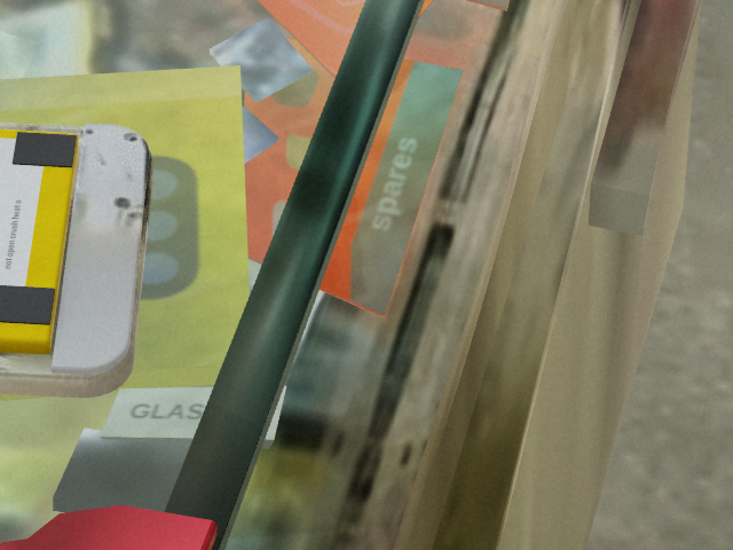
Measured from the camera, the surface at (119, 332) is 55.1 cm away.
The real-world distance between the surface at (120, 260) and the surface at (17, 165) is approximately 3.6 cm.
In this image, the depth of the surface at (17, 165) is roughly 58.5 cm.
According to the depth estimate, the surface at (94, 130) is 59.7 cm from the camera.
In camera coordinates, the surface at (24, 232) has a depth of 57.0 cm.
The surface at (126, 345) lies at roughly 54.9 cm from the camera.
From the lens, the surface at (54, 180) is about 58.3 cm away.
